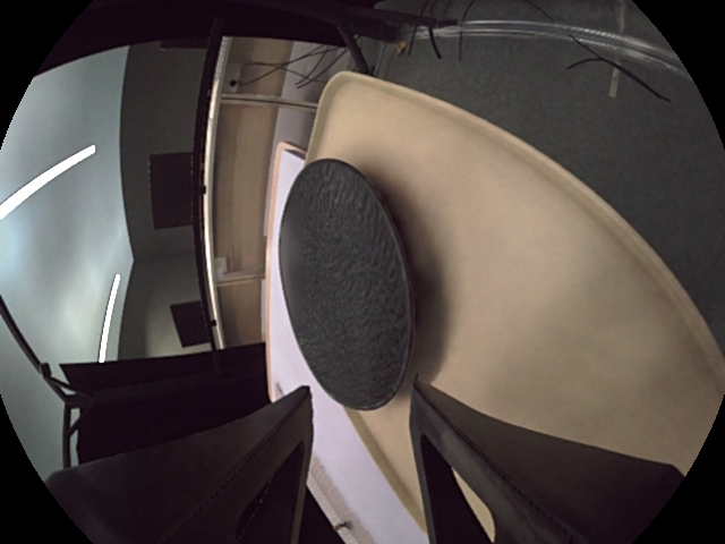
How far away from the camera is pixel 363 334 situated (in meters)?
0.20

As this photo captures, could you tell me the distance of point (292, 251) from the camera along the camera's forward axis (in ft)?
0.90

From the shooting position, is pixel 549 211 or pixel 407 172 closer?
pixel 549 211

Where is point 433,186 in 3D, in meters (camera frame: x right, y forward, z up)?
(0.039, 0.136, 0.047)

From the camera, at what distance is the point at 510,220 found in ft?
0.34

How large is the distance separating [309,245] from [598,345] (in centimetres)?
23.8

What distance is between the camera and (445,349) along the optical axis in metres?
0.14

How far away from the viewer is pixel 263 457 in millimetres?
34

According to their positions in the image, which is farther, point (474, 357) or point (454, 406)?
point (474, 357)

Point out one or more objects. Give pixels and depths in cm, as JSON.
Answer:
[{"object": "black textured plate", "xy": [373, 338], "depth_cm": 18.2}]

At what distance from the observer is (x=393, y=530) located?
9.05 inches

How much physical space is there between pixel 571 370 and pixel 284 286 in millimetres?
281

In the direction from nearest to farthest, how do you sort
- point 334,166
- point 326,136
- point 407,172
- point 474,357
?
point 474,357, point 407,172, point 334,166, point 326,136

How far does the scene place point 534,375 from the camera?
98mm

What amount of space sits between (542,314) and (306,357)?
0.775 ft

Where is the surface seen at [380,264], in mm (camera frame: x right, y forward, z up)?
(11, 161, 4)

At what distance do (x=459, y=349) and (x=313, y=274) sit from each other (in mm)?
166

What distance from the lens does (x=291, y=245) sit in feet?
0.90
